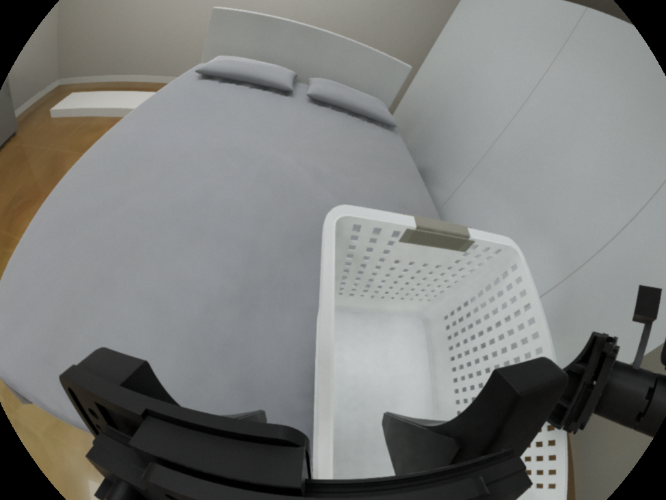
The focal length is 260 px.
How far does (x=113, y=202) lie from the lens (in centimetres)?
50.5

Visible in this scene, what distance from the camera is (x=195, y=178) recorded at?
2.178 ft

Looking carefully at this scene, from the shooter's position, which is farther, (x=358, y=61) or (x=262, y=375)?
(x=358, y=61)

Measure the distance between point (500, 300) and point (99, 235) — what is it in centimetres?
81.8

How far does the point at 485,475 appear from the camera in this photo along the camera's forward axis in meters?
0.025

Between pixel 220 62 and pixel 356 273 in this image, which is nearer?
pixel 356 273

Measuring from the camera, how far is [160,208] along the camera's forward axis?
559 mm

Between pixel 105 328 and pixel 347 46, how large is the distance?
1900 mm

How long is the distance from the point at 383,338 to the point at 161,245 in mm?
524

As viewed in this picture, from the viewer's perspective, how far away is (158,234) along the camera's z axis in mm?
519

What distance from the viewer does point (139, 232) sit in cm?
49.9

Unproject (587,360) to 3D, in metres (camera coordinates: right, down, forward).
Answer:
(0.249, 0.110, 0.143)

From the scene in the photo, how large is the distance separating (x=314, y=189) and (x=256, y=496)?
0.838 metres

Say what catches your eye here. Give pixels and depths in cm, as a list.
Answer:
- white laundry basket (361, 371): 37.9 cm

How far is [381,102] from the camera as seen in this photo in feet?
5.057

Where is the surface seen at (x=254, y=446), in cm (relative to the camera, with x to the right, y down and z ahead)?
(-1.2, 3.0, 3.0)

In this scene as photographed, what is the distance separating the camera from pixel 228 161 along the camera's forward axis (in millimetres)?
759

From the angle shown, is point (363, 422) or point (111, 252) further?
point (111, 252)
